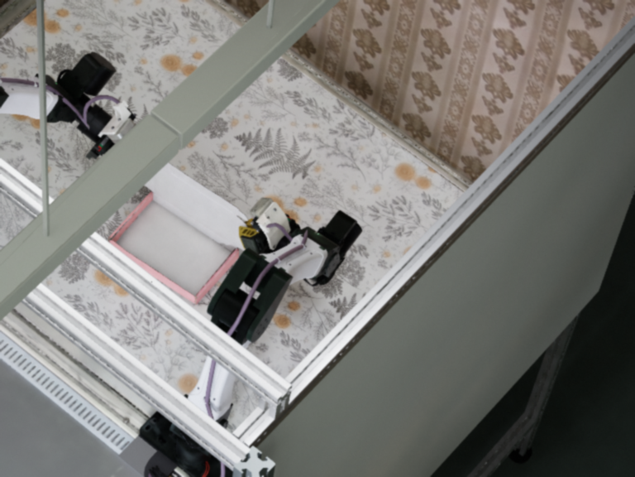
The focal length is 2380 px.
| the surface at (582, 55) observed depth (m) | 4.0 |
| deeper of the surface at (542, 415) and the surface at (262, 69) | surface at (542, 415) |
| the surface at (408, 122) vs the surface at (626, 127) closest | surface at (626, 127) |
| the surface at (315, 354) distance from lens (m) | 3.2 |
| distance between the surface at (315, 354) and the surface at (62, 118) (m) | 1.2 |
| the surface at (62, 118) distance from lens (m) | 4.2 |
